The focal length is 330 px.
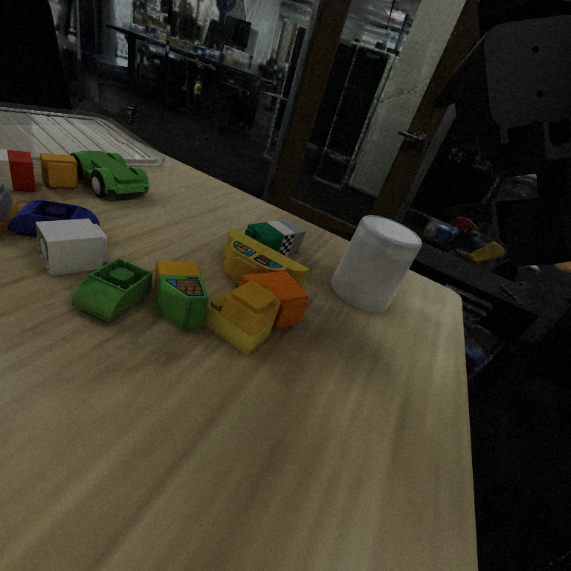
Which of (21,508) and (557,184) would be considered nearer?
(21,508)

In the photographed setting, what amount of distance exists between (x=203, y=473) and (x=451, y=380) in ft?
0.773

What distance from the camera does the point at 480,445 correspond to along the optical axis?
1.374 meters

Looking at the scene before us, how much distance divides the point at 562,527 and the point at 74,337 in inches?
65.93

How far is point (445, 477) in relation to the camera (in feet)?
0.729

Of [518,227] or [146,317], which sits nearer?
[518,227]

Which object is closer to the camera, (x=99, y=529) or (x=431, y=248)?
(x=99, y=529)

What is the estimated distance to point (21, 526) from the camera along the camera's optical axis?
0.142 metres

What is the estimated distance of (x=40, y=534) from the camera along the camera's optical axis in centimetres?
14.1

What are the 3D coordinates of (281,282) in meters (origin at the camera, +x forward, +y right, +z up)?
(0.298, -0.004, 0.003)

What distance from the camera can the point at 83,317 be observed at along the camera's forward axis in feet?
0.794

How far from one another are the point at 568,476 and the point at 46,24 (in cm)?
246.2

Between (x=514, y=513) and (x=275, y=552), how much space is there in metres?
1.452

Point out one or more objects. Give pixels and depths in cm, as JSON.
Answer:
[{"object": "green toy car", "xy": [97, 165], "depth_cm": 40.1}, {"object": "white mug", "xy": [381, 270], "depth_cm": 33.5}, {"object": "white toy block", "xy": [75, 241], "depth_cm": 26.2}, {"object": "yellow block", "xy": [227, 314], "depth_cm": 25.2}, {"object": "green block", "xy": [103, 292], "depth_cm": 23.9}]

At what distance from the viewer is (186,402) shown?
0.211 metres

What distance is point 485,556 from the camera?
102.2 cm

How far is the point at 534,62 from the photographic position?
0.155m

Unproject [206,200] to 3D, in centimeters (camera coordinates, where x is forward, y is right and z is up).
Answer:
(47.8, -11.3, 12.2)
